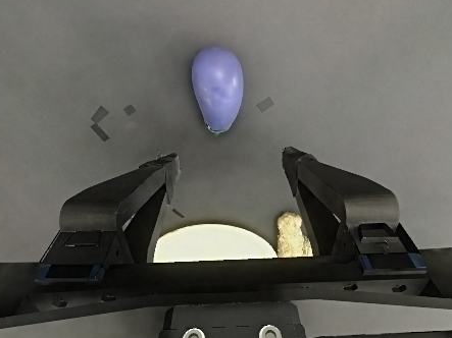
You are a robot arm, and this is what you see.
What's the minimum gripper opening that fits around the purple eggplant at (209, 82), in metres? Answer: I'd put it at 0.036 m.
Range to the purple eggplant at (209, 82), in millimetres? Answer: About 195 mm from the camera.
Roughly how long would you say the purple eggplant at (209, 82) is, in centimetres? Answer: I'd say 6.3 cm.
